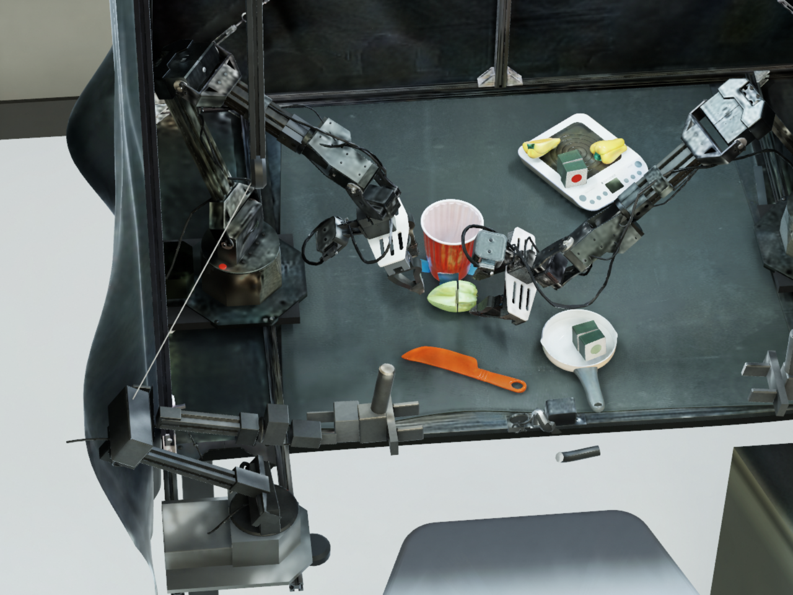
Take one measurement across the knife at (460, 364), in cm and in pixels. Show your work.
True size ≈ 19.0 cm
Endpoints: (412, 350), (525, 384)
Size in pixels = sqrt((525 - 412)^2 + (384 - 350)^2) = 118 px
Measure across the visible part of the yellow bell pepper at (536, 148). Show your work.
True size ≈ 5.5 cm
Endpoints: (524, 151), (556, 145)
Size in pixels = sqrt((556 - 524)^2 + (151 - 145)^2) = 33 px
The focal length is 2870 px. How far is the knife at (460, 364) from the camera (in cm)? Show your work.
Distance = focal length * true size / size in pixels = 2870 * 19.0 / 118 = 462.1 cm
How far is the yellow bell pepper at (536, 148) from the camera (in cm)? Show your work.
Distance = focal length * true size / size in pixels = 2870 * 5.5 / 33 = 478.3 cm
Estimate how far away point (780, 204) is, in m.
4.689
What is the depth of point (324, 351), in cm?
449.9
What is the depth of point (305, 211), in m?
4.710
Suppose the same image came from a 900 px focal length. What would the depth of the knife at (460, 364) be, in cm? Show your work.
Distance = focal length * true size / size in pixels = 900 * 19.0 / 118 = 144.9 cm
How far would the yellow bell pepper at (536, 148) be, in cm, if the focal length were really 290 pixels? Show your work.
Distance = focal length * true size / size in pixels = 290 * 5.5 / 33 = 48.3 cm
